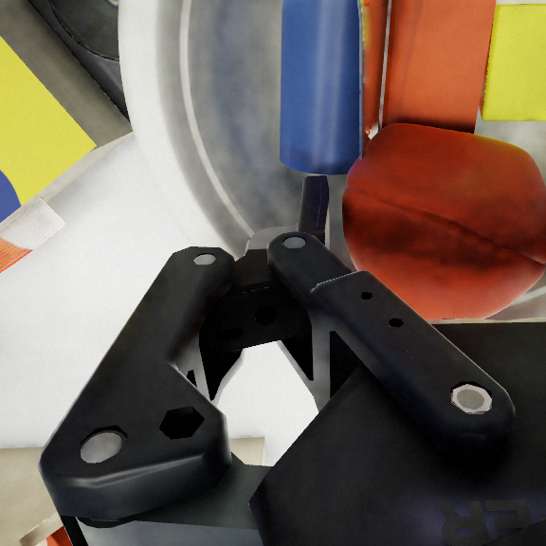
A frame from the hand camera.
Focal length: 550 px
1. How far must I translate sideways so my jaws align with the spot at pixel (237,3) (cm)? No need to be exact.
left 6
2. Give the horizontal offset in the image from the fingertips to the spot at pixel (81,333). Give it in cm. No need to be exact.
left 14
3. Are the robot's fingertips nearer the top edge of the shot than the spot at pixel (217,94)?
no
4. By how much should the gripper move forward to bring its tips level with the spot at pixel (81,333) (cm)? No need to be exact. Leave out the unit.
3
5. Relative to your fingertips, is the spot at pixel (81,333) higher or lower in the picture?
lower
